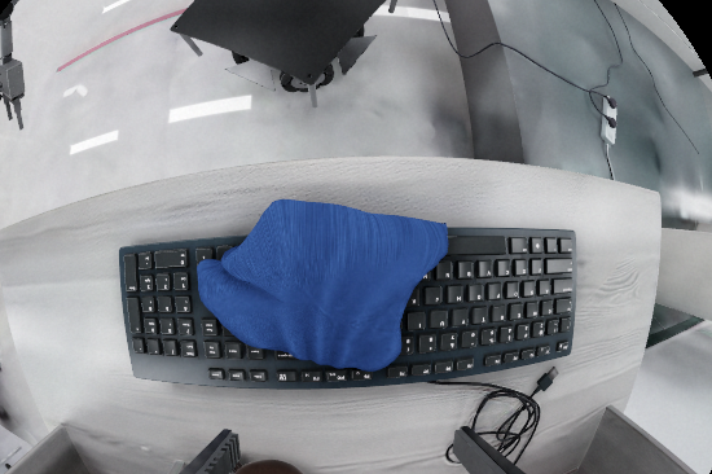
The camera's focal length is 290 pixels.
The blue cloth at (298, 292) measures 158 millimeters across.
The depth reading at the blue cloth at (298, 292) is 208 millimeters.
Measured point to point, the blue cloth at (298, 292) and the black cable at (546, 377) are 290 millimeters apart.
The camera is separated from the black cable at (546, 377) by 256 millimeters.
